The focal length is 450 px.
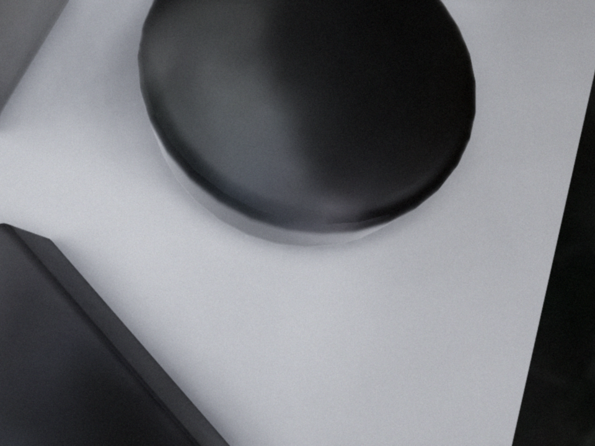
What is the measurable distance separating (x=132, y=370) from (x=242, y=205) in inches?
1.65

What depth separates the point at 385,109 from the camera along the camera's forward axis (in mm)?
102

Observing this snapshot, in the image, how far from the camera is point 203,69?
0.326ft

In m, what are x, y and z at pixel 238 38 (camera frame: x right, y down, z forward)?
(-0.013, -0.041, 0.101)

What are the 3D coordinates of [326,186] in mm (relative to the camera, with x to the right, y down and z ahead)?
(7, -8, 99)

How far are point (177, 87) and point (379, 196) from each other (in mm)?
50

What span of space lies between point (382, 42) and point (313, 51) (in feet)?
0.057

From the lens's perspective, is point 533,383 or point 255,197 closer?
point 255,197

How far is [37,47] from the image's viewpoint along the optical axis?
12.7 cm

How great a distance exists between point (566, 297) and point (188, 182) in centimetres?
91.7

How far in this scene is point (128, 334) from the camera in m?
0.116

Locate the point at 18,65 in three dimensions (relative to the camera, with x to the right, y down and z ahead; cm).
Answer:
(-7.3, -4.2, 12.3)

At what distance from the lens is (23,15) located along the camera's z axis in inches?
4.59

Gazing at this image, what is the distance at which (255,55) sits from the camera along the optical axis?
0.329ft

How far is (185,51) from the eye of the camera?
10.0 cm

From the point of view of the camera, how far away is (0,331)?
9.6 cm

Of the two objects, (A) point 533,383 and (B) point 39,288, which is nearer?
(B) point 39,288

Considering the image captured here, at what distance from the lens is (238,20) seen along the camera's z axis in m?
0.102

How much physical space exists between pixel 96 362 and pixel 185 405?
0.083 ft

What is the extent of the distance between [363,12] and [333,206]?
1.87 inches

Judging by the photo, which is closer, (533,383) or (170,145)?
(170,145)
